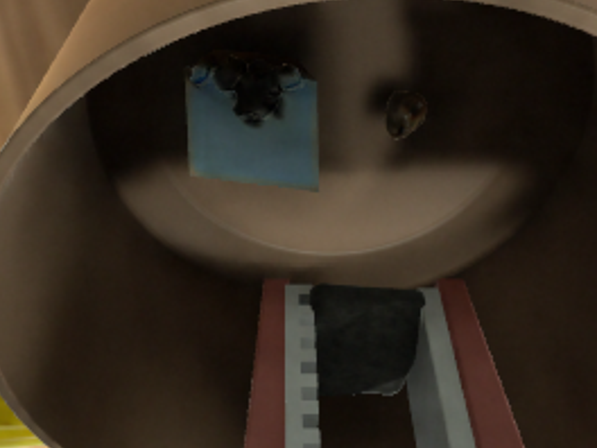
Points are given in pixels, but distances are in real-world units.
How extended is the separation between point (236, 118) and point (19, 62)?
0.042 meters

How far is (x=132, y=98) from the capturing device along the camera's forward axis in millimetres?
133

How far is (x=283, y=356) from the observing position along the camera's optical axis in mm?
92

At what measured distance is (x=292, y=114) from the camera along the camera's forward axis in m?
0.128

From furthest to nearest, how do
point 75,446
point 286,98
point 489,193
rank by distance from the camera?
point 489,193 > point 286,98 > point 75,446

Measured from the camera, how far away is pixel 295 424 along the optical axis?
0.084m

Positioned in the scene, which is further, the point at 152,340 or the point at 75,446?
the point at 152,340

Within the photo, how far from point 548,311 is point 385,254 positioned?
0.039 m

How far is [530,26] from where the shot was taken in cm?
12.6

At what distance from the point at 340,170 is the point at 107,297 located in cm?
5.2

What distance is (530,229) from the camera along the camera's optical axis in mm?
144

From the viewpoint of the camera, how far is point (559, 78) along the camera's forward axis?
0.425 feet

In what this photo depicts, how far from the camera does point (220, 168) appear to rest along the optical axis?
0.140 meters

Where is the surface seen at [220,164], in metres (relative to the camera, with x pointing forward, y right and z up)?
(0.139, -0.015, 0.012)

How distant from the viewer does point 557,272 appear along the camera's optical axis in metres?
0.133

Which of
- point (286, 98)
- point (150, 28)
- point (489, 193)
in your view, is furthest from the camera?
point (489, 193)

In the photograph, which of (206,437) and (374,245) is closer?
(206,437)

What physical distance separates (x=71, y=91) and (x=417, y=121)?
0.249 feet

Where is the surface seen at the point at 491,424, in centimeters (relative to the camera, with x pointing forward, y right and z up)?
(8.5, 2.3, -2.4)

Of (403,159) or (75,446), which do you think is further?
(403,159)

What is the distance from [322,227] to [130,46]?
0.095 m

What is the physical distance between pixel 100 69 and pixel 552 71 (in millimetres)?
92

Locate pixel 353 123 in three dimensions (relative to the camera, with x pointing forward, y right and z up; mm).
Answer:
(139, 11, 19)
